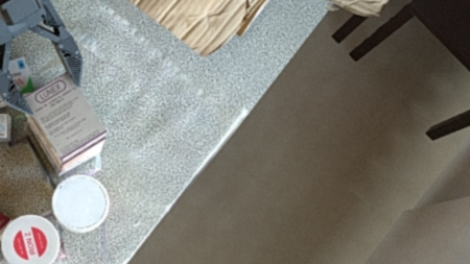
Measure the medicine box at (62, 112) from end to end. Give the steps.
True span ≈ 10.2 cm
Endpoints: (45, 84), (85, 148)
Span in the image = sqrt((85 - 45)^2 + (148 - 84)^2) = 75 px
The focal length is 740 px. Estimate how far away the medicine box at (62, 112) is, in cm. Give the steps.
Depth = focal length * true span / span in the image = 740 * 10.2 / 75 = 100.6 cm
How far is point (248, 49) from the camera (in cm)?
119.8
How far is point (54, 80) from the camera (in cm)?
100.6
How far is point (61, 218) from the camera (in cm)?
104.0
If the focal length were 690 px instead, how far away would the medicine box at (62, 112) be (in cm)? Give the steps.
Depth = focal length * true span / span in the image = 690 * 10.2 / 75 = 93.8 cm
